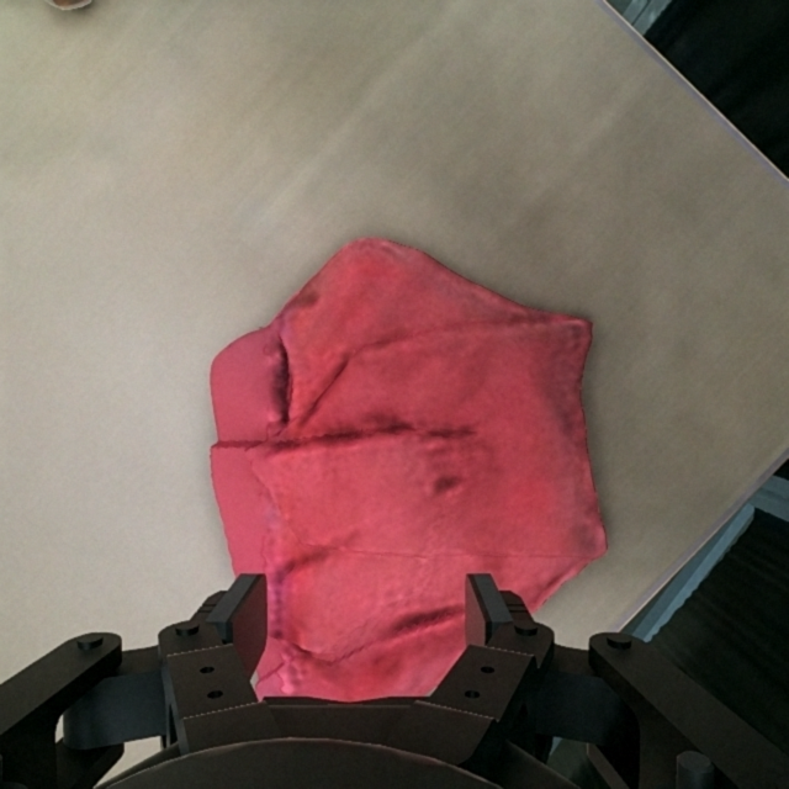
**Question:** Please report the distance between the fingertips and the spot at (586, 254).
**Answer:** 204 millimetres

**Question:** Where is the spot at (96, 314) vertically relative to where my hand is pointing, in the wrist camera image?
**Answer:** up by 92 millimetres

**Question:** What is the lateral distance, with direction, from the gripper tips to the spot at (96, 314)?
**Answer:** left by 135 millimetres

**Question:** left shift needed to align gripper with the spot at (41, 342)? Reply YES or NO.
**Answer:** YES

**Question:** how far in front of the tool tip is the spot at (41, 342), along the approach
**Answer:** 133 millimetres

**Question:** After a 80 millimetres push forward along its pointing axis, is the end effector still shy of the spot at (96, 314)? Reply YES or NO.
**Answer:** YES

